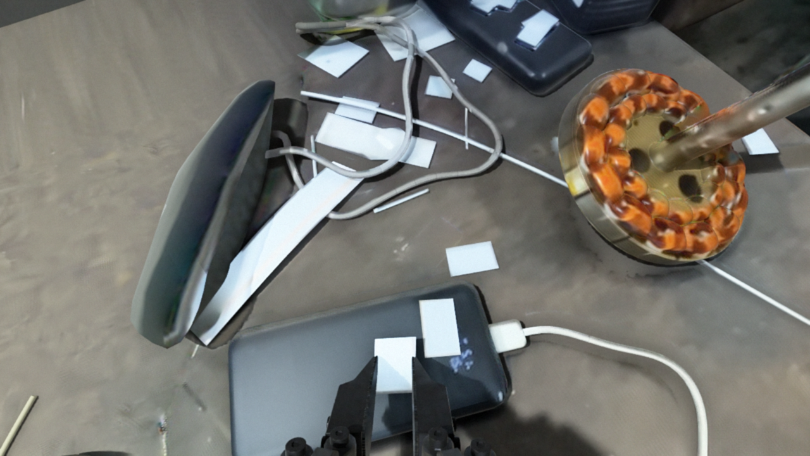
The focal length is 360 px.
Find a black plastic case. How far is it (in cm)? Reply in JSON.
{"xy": [553, 58], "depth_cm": 27.9}
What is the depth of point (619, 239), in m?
0.208
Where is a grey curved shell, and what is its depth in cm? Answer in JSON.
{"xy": [165, 304], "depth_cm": 17.8}
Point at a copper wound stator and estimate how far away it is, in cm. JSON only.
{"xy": [694, 203], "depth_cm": 21.4}
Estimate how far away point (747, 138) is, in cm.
26.8
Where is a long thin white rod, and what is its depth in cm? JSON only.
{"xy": [743, 286], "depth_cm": 22.1}
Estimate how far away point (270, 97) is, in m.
0.236
